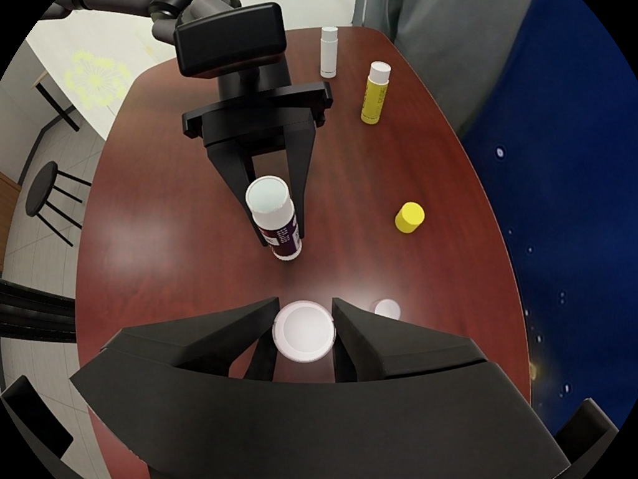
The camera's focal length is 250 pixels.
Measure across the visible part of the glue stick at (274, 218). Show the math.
Actual span ≈ 2.3 cm
Edges: (257, 225), (294, 212)
Span in the image = √((294 − 257)² + (225 − 212)²) = 39 px
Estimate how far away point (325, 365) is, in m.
0.212
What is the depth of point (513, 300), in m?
0.227
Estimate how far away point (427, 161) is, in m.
0.287
